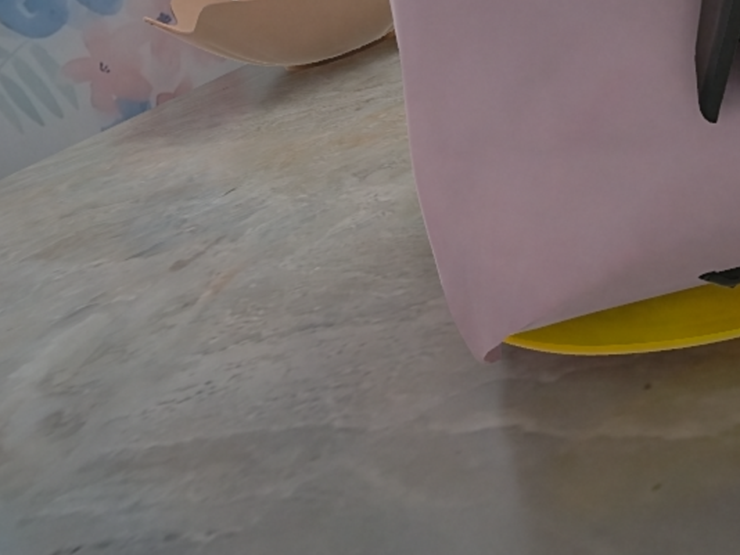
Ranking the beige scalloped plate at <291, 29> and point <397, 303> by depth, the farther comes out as the beige scalloped plate at <291, 29>.
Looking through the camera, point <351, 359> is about 259 millimetres away.
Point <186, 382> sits 283 millimetres from the camera.
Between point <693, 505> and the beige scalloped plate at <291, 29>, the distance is 500 millimetres.
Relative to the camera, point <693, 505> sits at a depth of 163 millimetres.
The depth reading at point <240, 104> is 638 millimetres.
